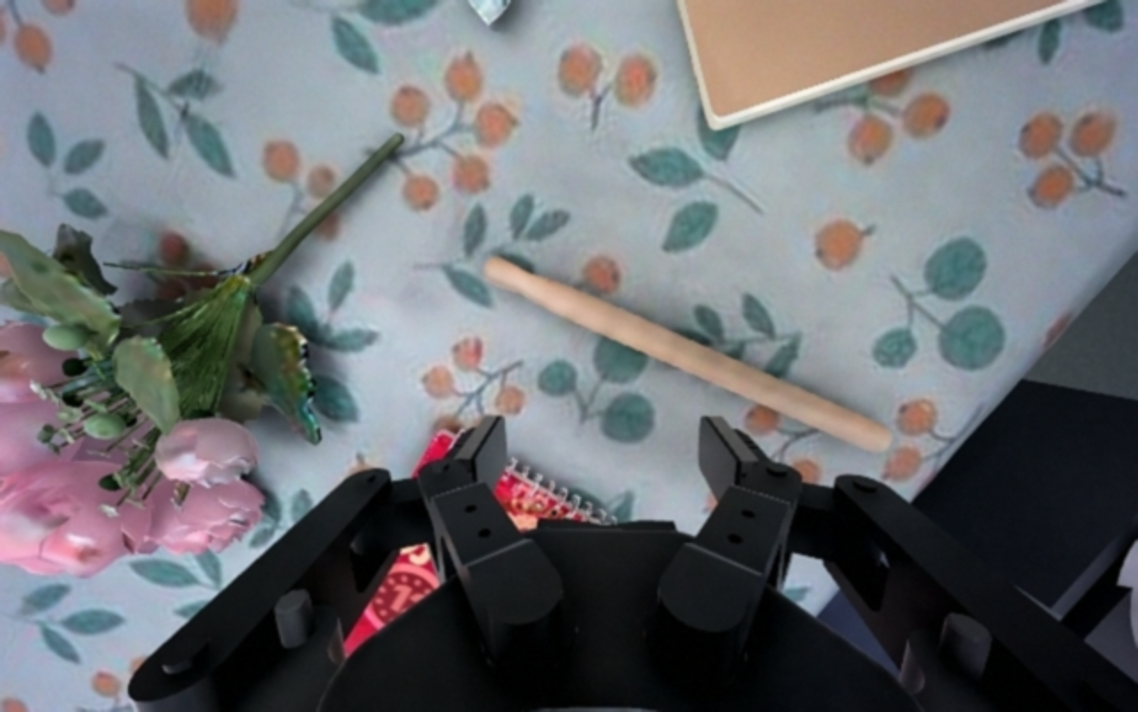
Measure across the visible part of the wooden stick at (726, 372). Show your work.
Real size ≈ 23.1 cm
Opposite edges: (485, 265), (889, 444)
Size in the image = √((889 − 485)² + (444 − 265)²) = 442 px
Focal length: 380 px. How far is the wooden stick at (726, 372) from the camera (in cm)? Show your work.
Distance = focal length × real size / size in the image = 380 × 23.1 / 442 = 19.9 cm
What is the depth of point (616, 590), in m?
0.067
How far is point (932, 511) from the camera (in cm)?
31.6
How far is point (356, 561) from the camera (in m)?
0.100
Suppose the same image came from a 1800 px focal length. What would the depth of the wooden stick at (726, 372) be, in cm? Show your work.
Distance = focal length × real size / size in the image = 1800 × 23.1 / 442 = 94.1 cm
